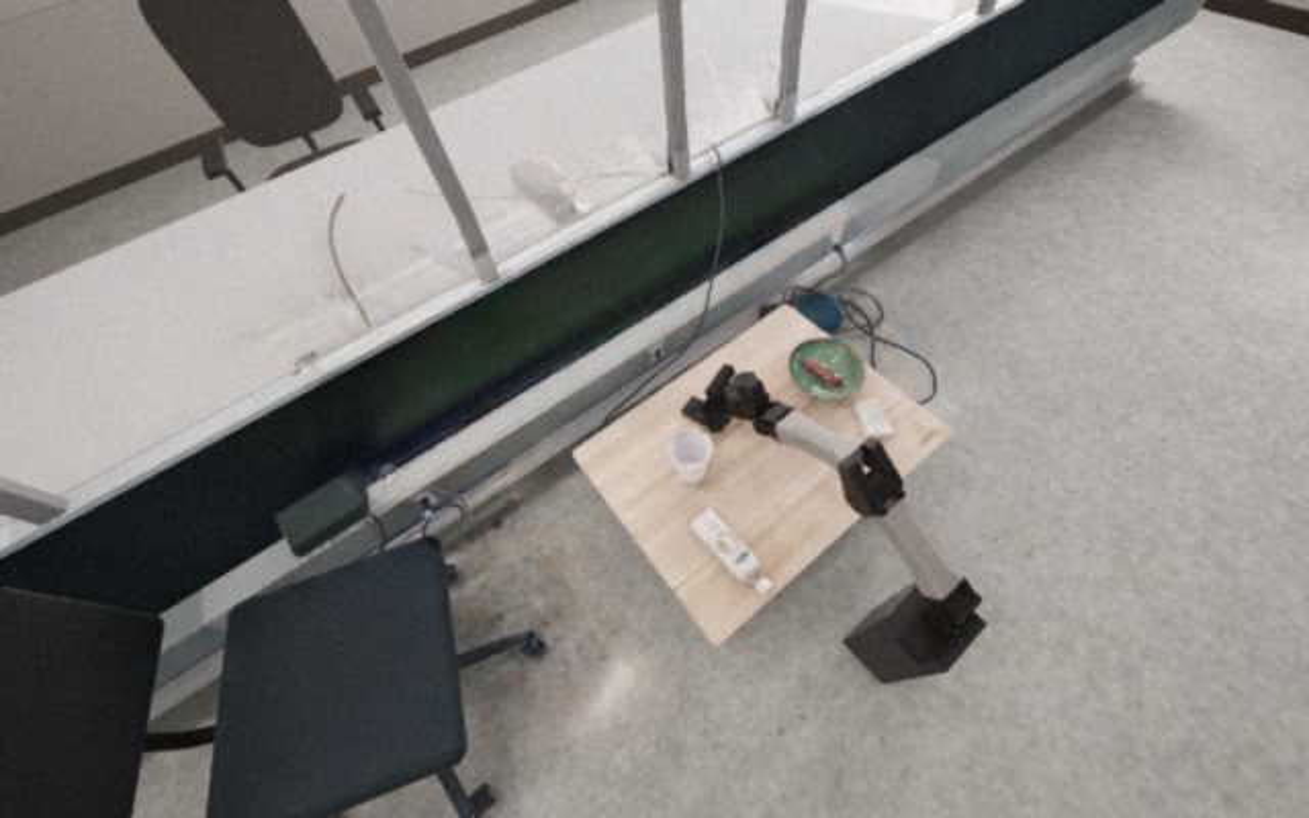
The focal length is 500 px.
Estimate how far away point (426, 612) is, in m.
1.13
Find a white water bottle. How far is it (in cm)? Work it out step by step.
Location: (720, 538)
Opposite edges: (698, 515), (758, 581)
Span in pixels = √((758 - 698)² + (581 - 515)²) = 89 px
Actual span ≈ 19.1 cm
Distance from the camera = focal length · actual span / span in pixels = 500 · 19.1 / 89 = 107.3 cm
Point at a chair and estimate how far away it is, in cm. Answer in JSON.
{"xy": [326, 729], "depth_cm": 103.0}
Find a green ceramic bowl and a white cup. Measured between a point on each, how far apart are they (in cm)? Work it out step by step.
Green ceramic bowl: at (835, 360), depth ≈ 140.3 cm
White cup: at (690, 442), depth ≈ 123.9 cm
Difference in the image plane ≈ 47.1 cm
Depth difference = 140.3 - 123.9 = 16.4 cm
Straight-line distance = √(difference in the image plane² + depth difference²) = √(47.1² + 16.4²) = 49.9 cm
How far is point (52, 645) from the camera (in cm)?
86.3
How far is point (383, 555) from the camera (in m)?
1.22
